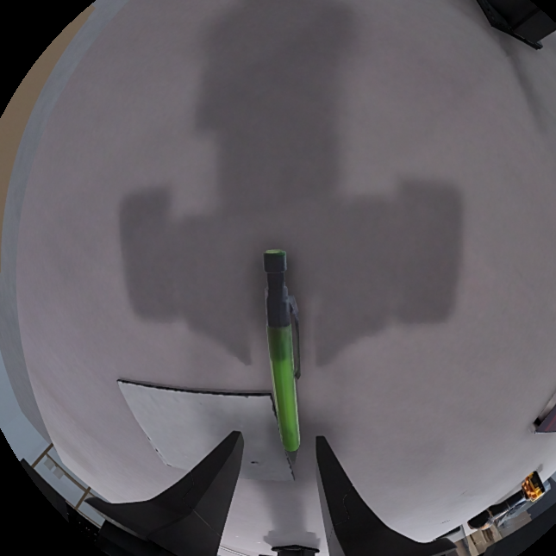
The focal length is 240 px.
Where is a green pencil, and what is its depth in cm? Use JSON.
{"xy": [274, 314], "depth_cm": 10.8}
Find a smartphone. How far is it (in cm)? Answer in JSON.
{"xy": [535, 429], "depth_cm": 14.6}
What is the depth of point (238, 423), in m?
0.135
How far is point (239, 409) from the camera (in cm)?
13.2
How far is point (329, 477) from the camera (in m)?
0.067
